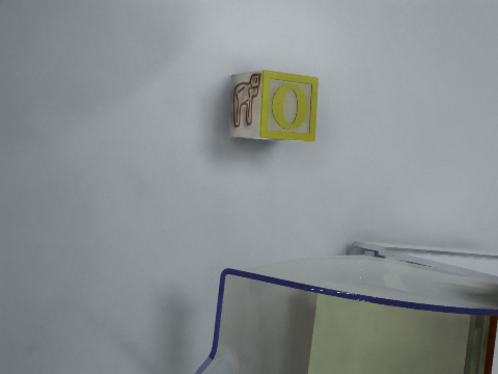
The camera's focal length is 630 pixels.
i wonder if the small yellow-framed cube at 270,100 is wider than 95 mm No.
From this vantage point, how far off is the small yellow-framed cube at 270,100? I'd estimate 271 mm.
